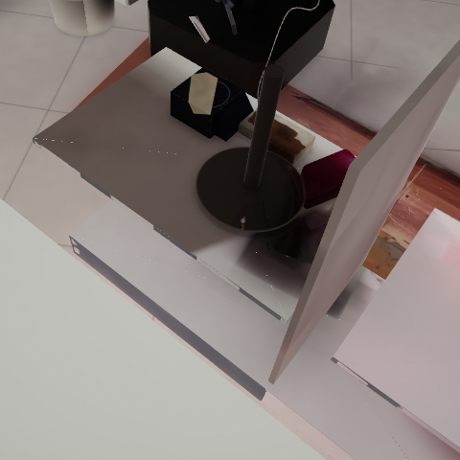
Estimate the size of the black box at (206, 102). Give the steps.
Real size: about 17.5 cm
Edge pixels: (178, 85), (240, 122)
Apparent size = sqrt((240 - 178)^2 + (122 - 85)^2) = 72 px
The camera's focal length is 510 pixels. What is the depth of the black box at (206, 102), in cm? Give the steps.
Distance from the camera = focal length * real size / apparent size = 510 * 17.5 / 72 = 124.0 cm
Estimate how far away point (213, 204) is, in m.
1.104
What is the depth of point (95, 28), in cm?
227.8
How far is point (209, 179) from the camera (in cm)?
114.3
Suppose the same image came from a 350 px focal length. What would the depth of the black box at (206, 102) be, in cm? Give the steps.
Distance from the camera = focal length * real size / apparent size = 350 * 17.5 / 72 = 85.1 cm
